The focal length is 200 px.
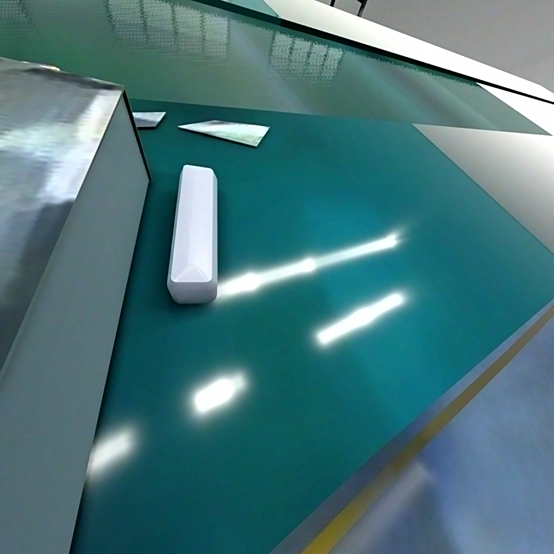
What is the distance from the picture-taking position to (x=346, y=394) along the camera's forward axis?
4.80 inches

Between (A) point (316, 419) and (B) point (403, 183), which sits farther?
(B) point (403, 183)

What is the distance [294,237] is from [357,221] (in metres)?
0.078

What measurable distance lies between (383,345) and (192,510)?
135 millimetres

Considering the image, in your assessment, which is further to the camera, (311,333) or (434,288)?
(434,288)

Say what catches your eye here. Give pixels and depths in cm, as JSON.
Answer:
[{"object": "white elongated block", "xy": [188, 241], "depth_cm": 11.3}, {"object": "paper scrap", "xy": [243, 134], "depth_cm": 22.1}]

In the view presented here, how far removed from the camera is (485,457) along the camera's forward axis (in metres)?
0.859

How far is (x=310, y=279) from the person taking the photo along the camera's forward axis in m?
0.155

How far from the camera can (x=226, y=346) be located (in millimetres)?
117

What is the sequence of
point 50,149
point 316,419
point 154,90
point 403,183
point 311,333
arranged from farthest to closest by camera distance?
point 403,183, point 154,90, point 311,333, point 316,419, point 50,149

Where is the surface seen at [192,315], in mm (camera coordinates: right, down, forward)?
(-50, 23, 121)

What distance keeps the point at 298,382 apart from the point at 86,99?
179 millimetres

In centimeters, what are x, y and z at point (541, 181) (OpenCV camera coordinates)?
(56.7, -20.6, 43.7)

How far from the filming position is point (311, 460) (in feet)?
0.336

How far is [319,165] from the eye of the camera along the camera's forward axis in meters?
0.236

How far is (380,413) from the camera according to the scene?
0.122 m

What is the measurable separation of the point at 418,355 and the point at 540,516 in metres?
1.450

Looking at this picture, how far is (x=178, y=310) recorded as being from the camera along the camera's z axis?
12.0cm
